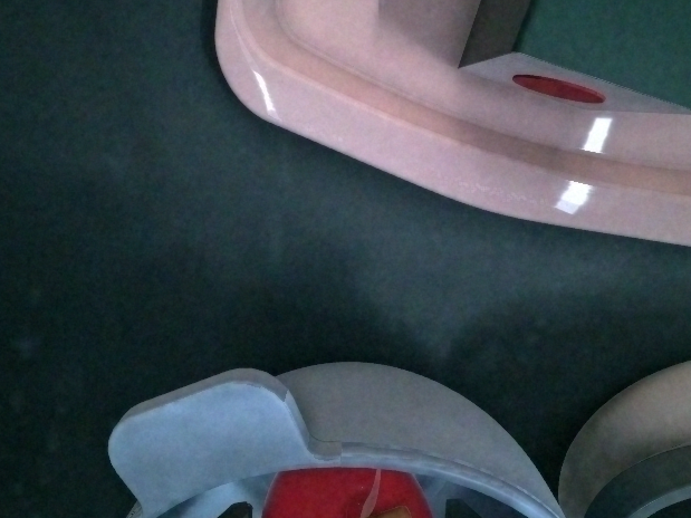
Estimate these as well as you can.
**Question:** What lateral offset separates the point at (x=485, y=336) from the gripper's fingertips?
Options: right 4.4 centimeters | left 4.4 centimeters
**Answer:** right 4.4 centimeters

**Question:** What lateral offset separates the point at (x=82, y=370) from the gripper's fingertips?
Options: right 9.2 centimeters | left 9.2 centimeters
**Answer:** left 9.2 centimeters

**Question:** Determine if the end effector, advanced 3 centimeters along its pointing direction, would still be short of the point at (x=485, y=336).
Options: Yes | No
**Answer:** No

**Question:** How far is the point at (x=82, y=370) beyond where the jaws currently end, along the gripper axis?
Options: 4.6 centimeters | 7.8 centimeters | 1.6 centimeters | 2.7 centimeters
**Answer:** 1.6 centimeters

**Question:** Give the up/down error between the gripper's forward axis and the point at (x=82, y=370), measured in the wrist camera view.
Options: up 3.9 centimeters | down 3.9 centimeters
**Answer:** up 3.9 centimeters

